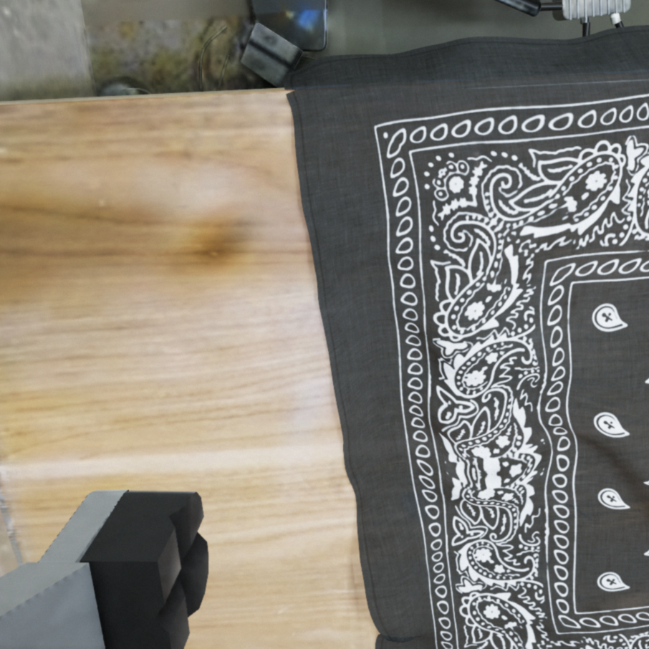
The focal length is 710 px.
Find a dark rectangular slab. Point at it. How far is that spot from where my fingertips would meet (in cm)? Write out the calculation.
Where the fingertips would meet: at (470, 523), depth ≈ 10.7 cm
Dark rectangular slab: at (285, 15), depth ≈ 113.8 cm
Ahead = object depth - fingertip depth = 113.8 - 10.7 = 103.1 cm
Right of the fingertips ≈ -21.8 cm
Down from the fingertips ≈ -49.5 cm
Straight-line distance = sqrt(ahead^2 + right^2 + down^2) = sqrt(103.1^2 + (-21.8)^2 + (-49.5)^2) = 116.4 cm
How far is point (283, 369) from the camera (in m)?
0.434
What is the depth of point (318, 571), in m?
0.488
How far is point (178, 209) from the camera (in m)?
0.396
